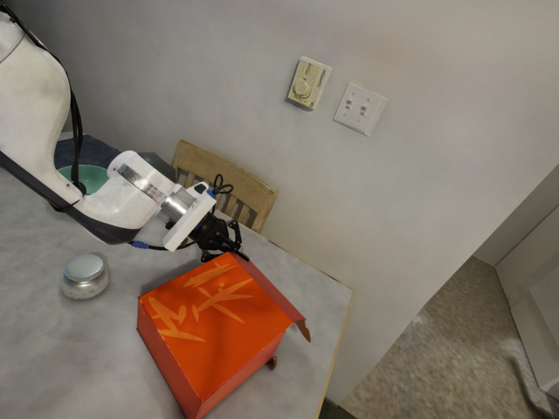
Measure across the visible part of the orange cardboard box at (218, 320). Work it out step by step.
Actual size ≈ 23.3 cm
Edge pixels: (190, 270), (250, 376)
Size in pixels = √((250 - 190)² + (376 - 270)²) = 122 px
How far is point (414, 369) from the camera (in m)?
1.59
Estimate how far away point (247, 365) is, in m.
0.47
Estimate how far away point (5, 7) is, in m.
0.26
